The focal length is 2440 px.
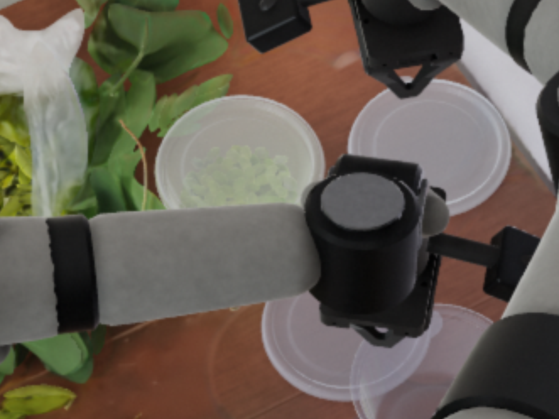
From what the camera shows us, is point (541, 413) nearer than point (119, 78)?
Yes

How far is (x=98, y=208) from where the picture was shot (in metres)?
1.71

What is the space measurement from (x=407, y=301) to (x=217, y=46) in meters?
0.44

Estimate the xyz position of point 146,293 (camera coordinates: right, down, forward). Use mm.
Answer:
(-72, 45, 1320)

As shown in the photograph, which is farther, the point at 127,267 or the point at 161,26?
the point at 161,26

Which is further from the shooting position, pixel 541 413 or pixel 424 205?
pixel 424 205

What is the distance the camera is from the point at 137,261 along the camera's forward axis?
1316mm

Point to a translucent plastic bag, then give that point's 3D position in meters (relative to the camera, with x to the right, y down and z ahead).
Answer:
(14, 66), at (-0.188, -0.101, 1.745)

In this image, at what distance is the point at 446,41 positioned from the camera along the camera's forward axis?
160.8cm

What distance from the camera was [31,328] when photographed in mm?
1317

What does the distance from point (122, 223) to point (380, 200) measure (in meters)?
0.14

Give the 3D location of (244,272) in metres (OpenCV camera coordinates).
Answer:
(-0.019, 0.034, 1.327)

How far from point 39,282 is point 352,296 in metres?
0.17

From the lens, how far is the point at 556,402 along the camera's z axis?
1.03 meters

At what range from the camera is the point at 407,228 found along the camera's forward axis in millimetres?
1330

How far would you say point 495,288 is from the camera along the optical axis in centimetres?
148.7

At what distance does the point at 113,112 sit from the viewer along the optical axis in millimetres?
1815

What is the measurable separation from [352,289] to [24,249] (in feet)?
0.59
